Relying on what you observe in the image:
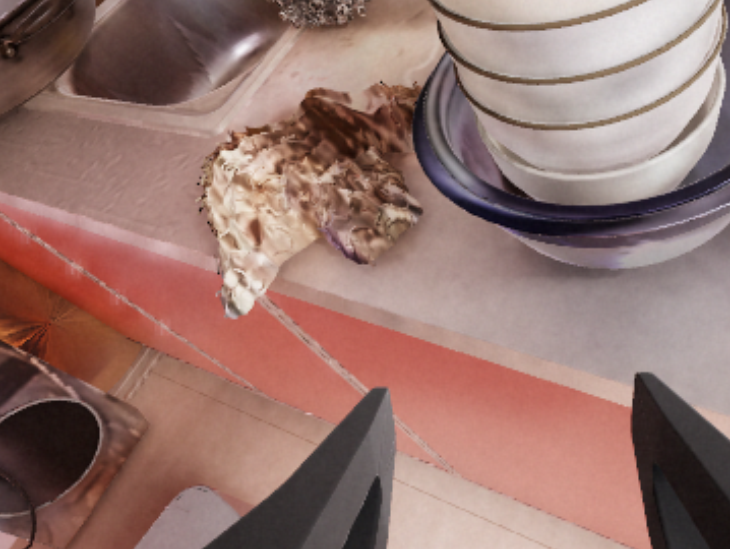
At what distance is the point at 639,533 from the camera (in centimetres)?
71.3

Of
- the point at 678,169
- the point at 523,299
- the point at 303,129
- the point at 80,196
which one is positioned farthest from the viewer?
the point at 80,196

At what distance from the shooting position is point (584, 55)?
185 millimetres

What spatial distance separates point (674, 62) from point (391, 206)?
0.19 m

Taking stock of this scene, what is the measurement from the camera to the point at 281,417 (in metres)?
1.30

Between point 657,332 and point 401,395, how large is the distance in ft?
1.32

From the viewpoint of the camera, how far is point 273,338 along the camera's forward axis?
0.69m

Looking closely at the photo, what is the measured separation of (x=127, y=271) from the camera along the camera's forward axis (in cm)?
74.3

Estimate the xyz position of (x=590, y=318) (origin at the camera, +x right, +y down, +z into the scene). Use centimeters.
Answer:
(10.9, 2.1, 28.1)

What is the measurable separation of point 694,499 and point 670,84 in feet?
0.57

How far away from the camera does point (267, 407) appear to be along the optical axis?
132.3 centimetres

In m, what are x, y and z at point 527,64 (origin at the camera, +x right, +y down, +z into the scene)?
(0.056, -0.073, 0.196)

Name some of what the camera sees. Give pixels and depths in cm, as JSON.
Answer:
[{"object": "brown crumpled rag", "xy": [253, 226], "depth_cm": 37.4}]

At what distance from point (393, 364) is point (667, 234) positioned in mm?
353

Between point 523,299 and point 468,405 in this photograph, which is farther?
point 468,405

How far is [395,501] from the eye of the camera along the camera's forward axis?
1106mm

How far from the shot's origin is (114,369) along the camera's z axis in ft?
4.82
